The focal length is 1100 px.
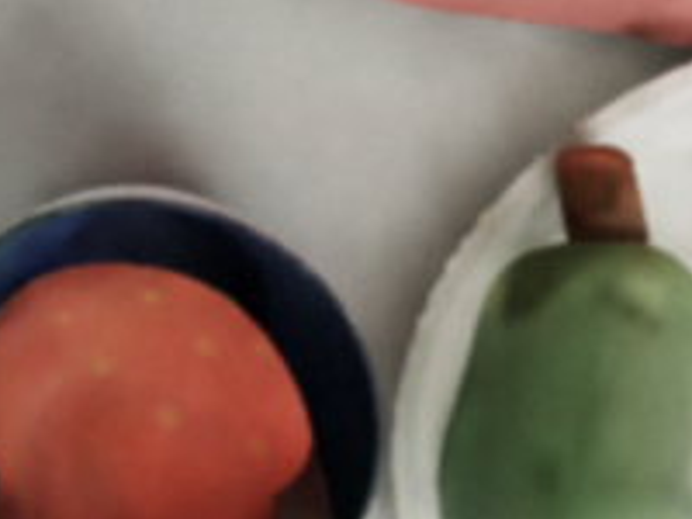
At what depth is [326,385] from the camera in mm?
203

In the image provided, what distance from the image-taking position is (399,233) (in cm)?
25.7

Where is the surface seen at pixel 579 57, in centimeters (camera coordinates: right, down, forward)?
(5.1, -4.6, 25.5)

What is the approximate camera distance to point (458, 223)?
25.9cm

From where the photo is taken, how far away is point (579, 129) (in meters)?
0.24

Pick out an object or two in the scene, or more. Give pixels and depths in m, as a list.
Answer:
- reddish-orange toy fruit (164, 503): 0.133 m
- green stuffed pear (631, 430): 0.200 m

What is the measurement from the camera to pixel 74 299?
0.14 metres

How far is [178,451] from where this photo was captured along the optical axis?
0.438 feet

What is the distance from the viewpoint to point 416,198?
25.6cm

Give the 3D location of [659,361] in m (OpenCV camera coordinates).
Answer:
(0.052, 0.017, 0.203)

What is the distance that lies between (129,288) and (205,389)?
18 mm

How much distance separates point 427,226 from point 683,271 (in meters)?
0.06

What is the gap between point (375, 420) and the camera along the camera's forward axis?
0.18 m

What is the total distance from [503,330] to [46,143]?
105mm
